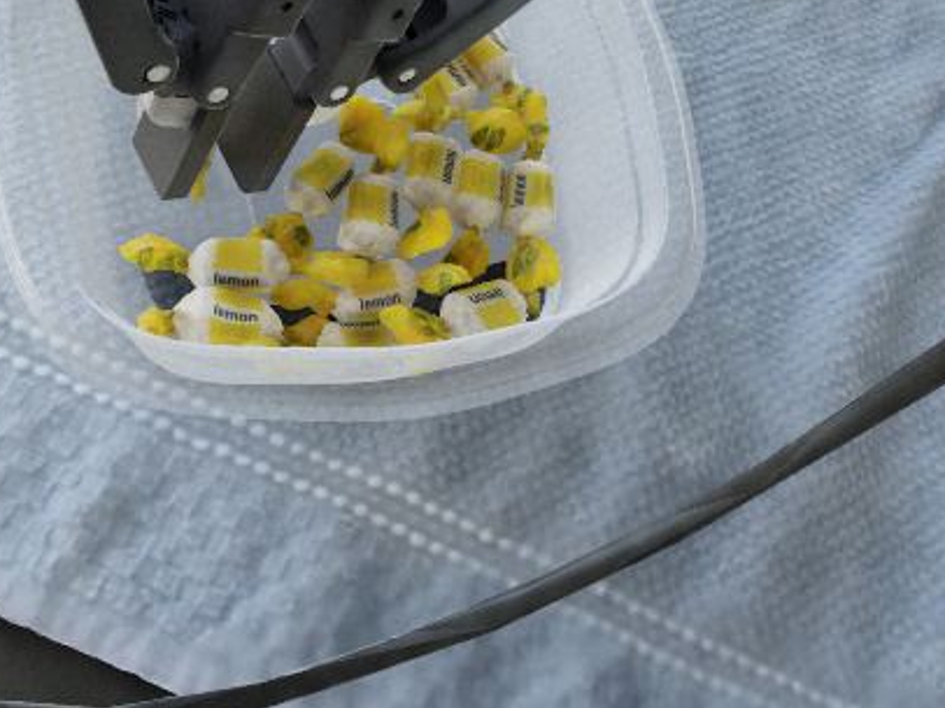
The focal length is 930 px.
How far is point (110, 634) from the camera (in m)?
0.22
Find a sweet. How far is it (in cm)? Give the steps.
Location: (380, 278)
Edges: (288, 309), (467, 271)
Span in the image = √((467 - 288)² + (309 - 271)²) = 183 px
True span ≈ 5.0 cm
Distance = focal length · true span / span in the image = 930 · 5.0 / 183 = 25.4 cm
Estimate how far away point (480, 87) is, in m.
0.29
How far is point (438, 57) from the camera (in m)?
0.23
